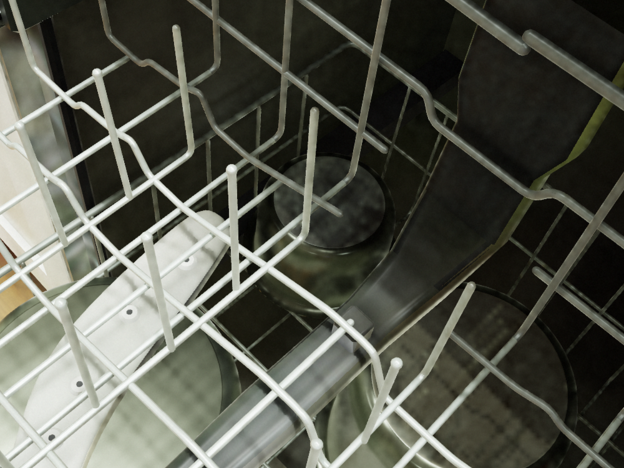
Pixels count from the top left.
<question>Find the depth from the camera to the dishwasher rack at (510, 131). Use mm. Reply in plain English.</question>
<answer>Looking through the camera, the dishwasher rack at (510, 131) is about 323 millimetres away.</answer>
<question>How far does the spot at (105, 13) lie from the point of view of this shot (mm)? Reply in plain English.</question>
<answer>The spot at (105, 13) has a depth from the camera of 450 millimetres.</answer>
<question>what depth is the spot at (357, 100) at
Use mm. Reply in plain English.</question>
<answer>The photo places the spot at (357, 100) at a depth of 910 millimetres.</answer>
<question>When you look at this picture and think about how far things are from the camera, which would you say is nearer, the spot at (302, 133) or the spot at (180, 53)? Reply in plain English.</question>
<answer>Of the spot at (180, 53) and the spot at (302, 133), the one nearer the lens is the spot at (180, 53).</answer>
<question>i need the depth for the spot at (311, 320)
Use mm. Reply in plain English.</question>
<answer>In this image, the depth of the spot at (311, 320) is roughly 883 millimetres.</answer>
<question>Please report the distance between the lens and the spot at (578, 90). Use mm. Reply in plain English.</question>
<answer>The range from the camera to the spot at (578, 90) is 285 millimetres.</answer>
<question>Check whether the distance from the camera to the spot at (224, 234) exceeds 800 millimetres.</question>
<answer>nope</answer>
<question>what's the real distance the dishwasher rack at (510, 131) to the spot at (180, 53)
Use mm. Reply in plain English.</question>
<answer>Straight-line distance, the dishwasher rack at (510, 131) to the spot at (180, 53): 153 millimetres.</answer>
